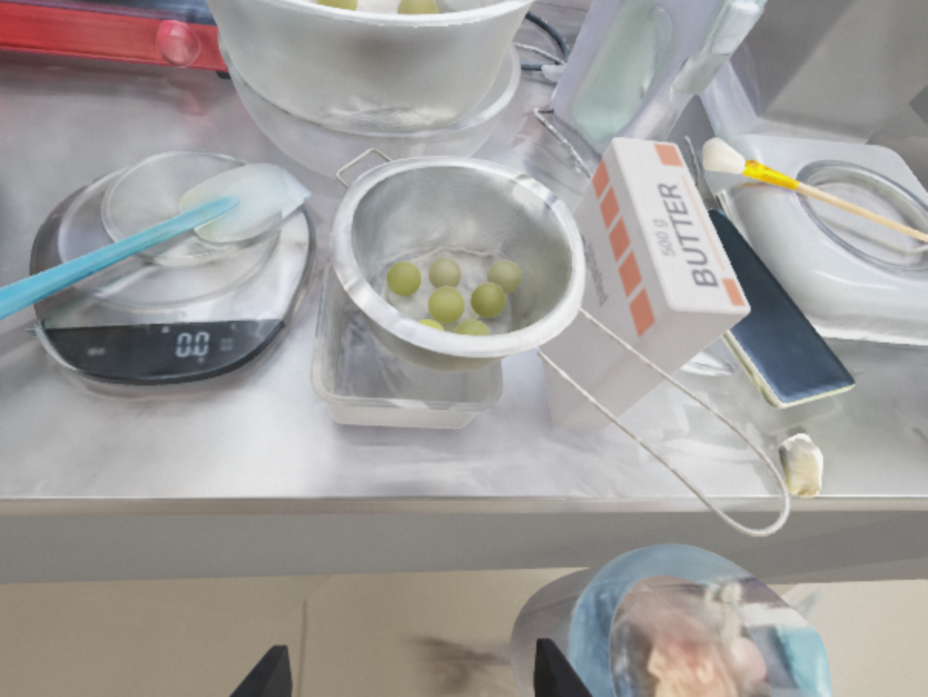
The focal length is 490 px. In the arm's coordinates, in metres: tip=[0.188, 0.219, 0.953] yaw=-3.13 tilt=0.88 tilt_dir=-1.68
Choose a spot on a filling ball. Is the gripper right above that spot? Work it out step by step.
Filling ball: at (403, 284)
Going straight down, the gripper lands at: (358, 636)
Error right in the picture ~ 0.001 m
Error up in the picture ~ 0.169 m
Picture right, in the arm's axes = (cos(yaw), sin(yaw)) = (cos(-3.13), sin(-3.13)) = (-1.000, -0.012)
Picture up, in the arm's axes = (-sin(yaw), cos(yaw)) = (0.012, -1.000)
Move = error right * picture right + error up * picture up = 0.001 * (-1.000, -0.012) + 0.169 * (0.012, -1.000) = (0.001, -0.169) m
Target = tip + move = (0.188, 0.219) + (0.001, -0.169) = (0.189, 0.050) m
Length of the move = sqrt(0.001**2 + (-0.169)**2) = 0.169 m
Lined up (within 0.02 m)? 0.169 >= 0.02, so no
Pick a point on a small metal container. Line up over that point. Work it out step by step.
Small metal container: at (432, 196)
Going straight down, the gripper lands at: (358, 636)
Error right in the picture ~ 0.015 m
Error up in the picture ~ 0.224 m
Picture right, in the arm's axes = (cos(yaw), sin(yaw)) = (cos(-3.13), sin(-3.13)) = (-1.000, -0.012)
Picture up, in the arm's axes = (-sin(yaw), cos(yaw)) = (0.012, -1.000)
Move = error right * picture right + error up * picture up = 0.015 * (-1.000, -0.012) + 0.224 * (0.012, -1.000) = (-0.012, -0.224) m
Target = tip + move = (0.188, 0.219) + (-0.012, -0.224) = (0.176, -0.005) m
Length of the move = sqrt((-0.012)**2 + (-0.224)**2) = 0.224 m
Lined up to begin with (within 0.02 m)? 0.224 >= 0.02, so no
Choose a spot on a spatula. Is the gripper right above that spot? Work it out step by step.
Spatula: at (215, 202)
Going straight down, the gripper lands at: (358, 636)
Error right in the picture ~ -0.126 m
Error up in the picture ~ 0.255 m
Picture right, in the arm's axes = (cos(yaw), sin(yaw)) = (cos(-3.13), sin(-3.13)) = (-1.000, -0.012)
Picture up, in the arm's axes = (-sin(yaw), cos(yaw)) = (0.012, -1.000)
Move = error right * picture right + error up * picture up = -0.126 * (-1.000, -0.012) + 0.255 * (0.012, -1.000) = (0.129, -0.253) m
Target = tip + move = (0.188, 0.219) + (0.129, -0.253) = (0.317, -0.034) m
Length of the move = sqrt(0.129**2 + (-0.253)**2) = 0.284 m
Lined up (within 0.02 m)? 0.284 >= 0.02, so no
